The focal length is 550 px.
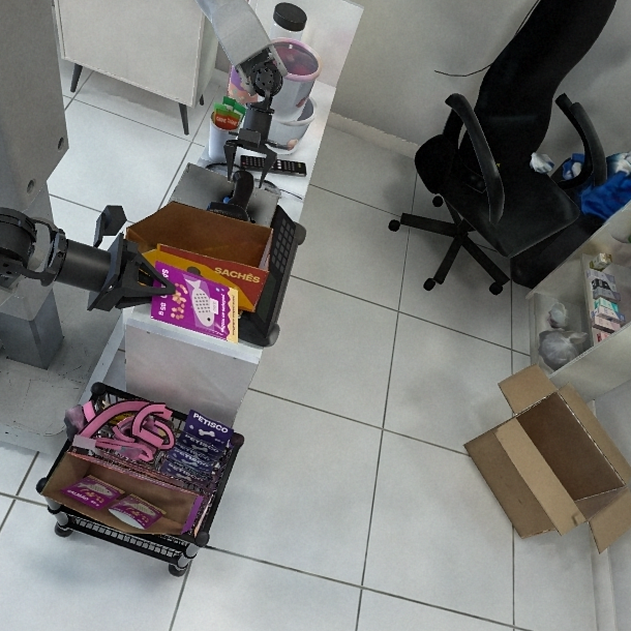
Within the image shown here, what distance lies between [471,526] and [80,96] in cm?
252.9

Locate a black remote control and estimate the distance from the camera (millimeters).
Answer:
[289,168], 1473 millimeters

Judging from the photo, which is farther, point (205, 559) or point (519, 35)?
point (519, 35)

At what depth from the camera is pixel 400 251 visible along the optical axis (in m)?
2.67

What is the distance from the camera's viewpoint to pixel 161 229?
1070 millimetres

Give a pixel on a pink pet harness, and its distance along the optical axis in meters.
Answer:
[146, 436], 1.285 meters

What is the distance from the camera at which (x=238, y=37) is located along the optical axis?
3.656ft

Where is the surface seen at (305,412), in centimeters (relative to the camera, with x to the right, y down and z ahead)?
(-3.7, 36.9, 211.4)

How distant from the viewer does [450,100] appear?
2.08m

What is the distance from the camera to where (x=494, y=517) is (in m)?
2.11

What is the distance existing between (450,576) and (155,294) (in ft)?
5.50

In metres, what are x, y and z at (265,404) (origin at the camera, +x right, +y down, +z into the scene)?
(-0.189, 0.336, 2.083)

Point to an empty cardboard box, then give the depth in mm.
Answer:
(570, 467), 2107 mm

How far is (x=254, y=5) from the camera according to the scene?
159.1cm

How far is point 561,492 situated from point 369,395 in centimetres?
76.2

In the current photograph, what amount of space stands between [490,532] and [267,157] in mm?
1653

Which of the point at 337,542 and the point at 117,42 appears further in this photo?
the point at 117,42

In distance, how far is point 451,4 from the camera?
2.35 metres

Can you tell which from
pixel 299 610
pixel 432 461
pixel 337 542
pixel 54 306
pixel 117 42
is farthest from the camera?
pixel 117 42

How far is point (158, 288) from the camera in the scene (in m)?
0.77

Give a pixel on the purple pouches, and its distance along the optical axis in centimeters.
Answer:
(108,492), 126.8 centimeters

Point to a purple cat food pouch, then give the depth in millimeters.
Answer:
[143,517], 1215 millimeters
